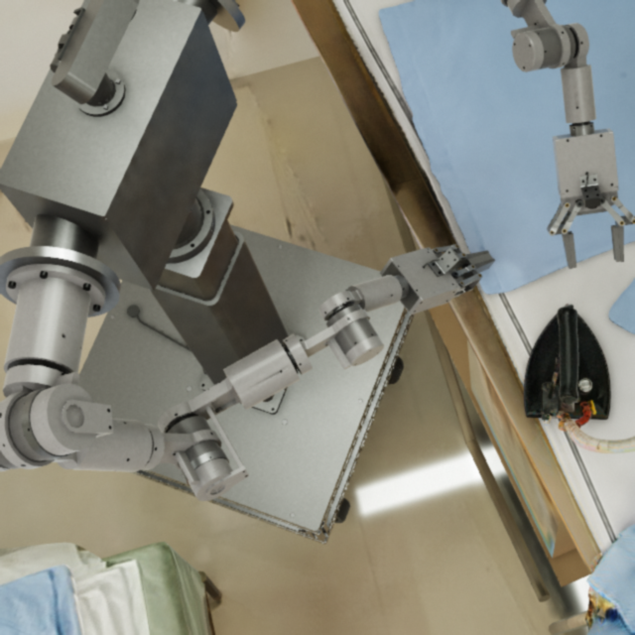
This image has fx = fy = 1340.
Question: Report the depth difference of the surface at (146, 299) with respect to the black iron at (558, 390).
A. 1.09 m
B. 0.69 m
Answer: B.

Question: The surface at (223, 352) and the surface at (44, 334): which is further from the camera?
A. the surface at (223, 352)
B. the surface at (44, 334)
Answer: A.

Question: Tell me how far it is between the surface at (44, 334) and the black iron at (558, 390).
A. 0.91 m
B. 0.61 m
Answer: A.

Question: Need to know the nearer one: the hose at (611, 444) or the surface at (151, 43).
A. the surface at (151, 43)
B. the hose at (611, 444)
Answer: A.

